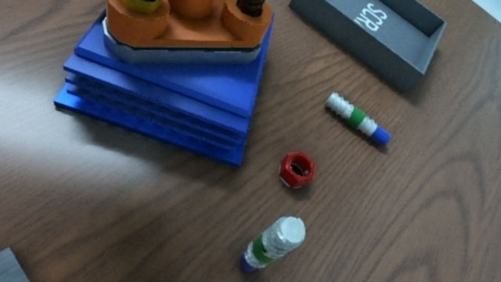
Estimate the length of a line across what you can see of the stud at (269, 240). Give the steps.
True size ≈ 1.9 cm
Endpoints: (264, 231), (279, 256)
Size in the image = sqrt((279 - 264)^2 + (256 - 231)^2) = 29 px
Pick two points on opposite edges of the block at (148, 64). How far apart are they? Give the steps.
True size ≈ 14.7 cm
Endpoints: (74, 47), (257, 90)
Size in the image = sqrt((257 - 74)^2 + (90 - 47)^2) = 188 px
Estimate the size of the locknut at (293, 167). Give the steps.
True size ≈ 3.4 cm
Endpoints: (283, 157), (308, 182)
Size in the image = sqrt((308 - 283)^2 + (182 - 157)^2) = 35 px
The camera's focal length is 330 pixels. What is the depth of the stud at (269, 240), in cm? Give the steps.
Distance from the camera = focal length * true size / size in the image = 330 * 1.9 / 29 = 21.6 cm
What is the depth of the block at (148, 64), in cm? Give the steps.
Distance from the camera = focal length * true size / size in the image = 330 * 14.7 / 188 = 25.8 cm
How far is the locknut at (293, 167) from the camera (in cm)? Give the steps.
Distance from the camera = focal length * true size / size in the image = 330 * 3.4 / 35 = 32.1 cm
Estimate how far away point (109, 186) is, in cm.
26.4
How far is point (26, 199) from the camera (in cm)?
23.8
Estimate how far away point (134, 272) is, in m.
0.238
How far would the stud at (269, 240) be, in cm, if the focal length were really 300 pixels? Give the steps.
Distance from the camera = focal length * true size / size in the image = 300 * 1.9 / 29 = 19.7 cm
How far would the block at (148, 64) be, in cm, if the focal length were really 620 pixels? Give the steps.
Distance from the camera = focal length * true size / size in the image = 620 * 14.7 / 188 = 48.5 cm
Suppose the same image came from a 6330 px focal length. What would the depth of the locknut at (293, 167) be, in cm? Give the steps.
Distance from the camera = focal length * true size / size in the image = 6330 * 3.4 / 35 = 614.9 cm
